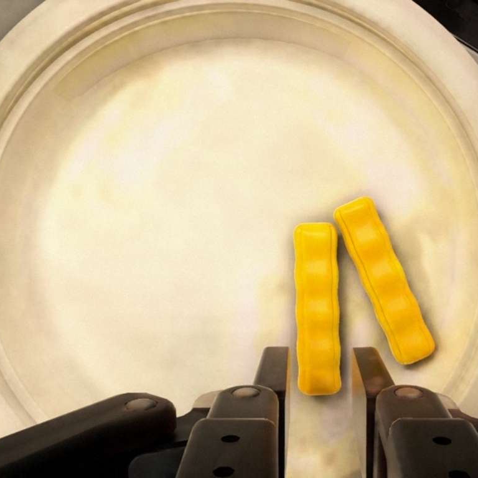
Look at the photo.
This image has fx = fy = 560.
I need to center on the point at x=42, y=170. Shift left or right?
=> left
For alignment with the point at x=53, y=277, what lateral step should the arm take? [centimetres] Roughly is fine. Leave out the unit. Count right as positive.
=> -8
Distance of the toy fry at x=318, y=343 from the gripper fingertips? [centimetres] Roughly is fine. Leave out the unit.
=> 2
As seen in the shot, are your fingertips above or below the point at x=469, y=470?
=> above
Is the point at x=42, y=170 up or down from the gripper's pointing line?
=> up
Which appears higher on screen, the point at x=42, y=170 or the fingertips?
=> the point at x=42, y=170
